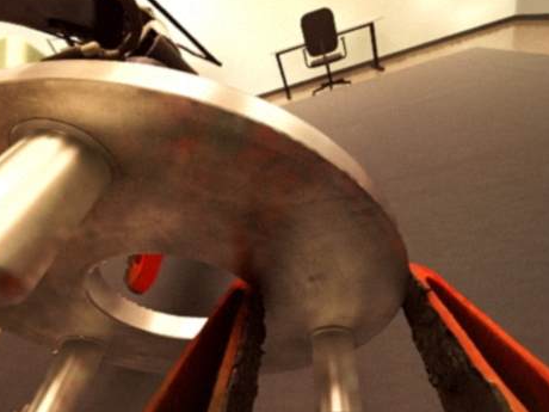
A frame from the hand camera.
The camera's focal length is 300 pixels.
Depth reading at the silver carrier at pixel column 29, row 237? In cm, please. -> 4 cm.
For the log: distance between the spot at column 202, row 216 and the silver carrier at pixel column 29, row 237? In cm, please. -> 3 cm.
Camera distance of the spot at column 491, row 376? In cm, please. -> 5 cm.
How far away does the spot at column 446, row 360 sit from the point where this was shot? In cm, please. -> 6 cm.
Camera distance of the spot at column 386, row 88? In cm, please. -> 69 cm.
